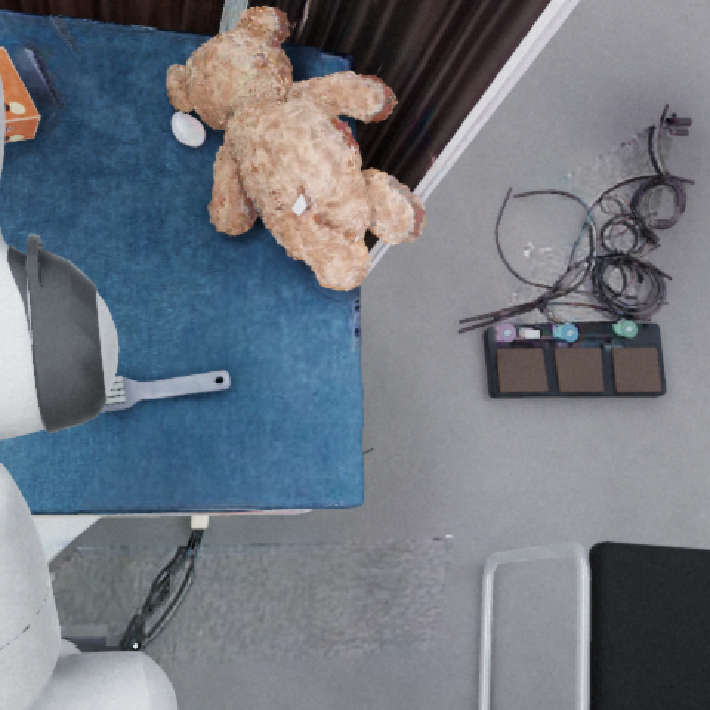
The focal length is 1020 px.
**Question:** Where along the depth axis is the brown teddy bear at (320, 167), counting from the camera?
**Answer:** The brown teddy bear at (320, 167) sits about 1168 millimetres away.

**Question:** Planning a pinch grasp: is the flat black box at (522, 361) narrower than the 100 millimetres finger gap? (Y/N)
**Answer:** N

